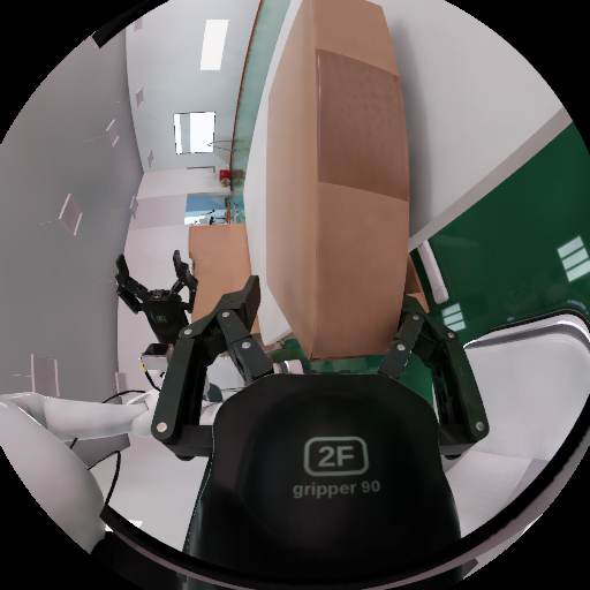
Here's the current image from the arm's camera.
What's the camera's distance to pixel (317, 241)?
95 mm.
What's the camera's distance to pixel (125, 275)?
292 mm.
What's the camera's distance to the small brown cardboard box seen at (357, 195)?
92 mm.
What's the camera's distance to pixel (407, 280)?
933 mm.
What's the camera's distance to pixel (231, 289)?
690 mm.
